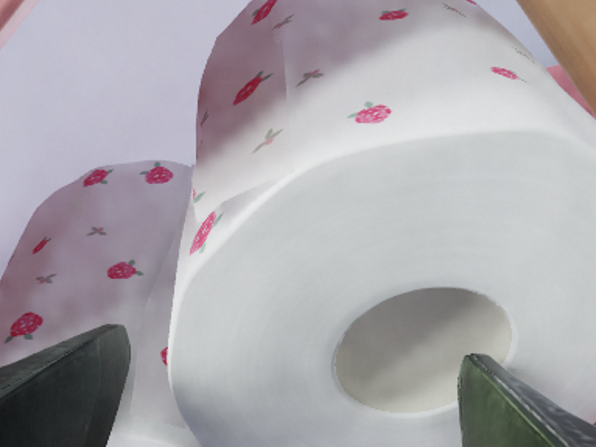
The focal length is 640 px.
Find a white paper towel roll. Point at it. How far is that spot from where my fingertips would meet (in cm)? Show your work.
Where the fingertips would meet: pixel (294, 323), depth ~ 14.1 cm
White paper towel roll: pixel (408, 116), depth ~ 10.9 cm
Ahead = object depth - fingertip depth = 10.9 - 14.1 = -3.2 cm
Right of the fingertips ~ 2.1 cm
Down from the fingertips ~ -3.7 cm
Total distance = sqrt(ahead**2 + right**2 + down**2) = sqrt((-3.2)**2 + 2.1**2 + (-3.7)**2) = 5.3 cm
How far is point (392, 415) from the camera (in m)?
0.150
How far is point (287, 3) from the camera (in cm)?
17.4
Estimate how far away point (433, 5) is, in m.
0.155
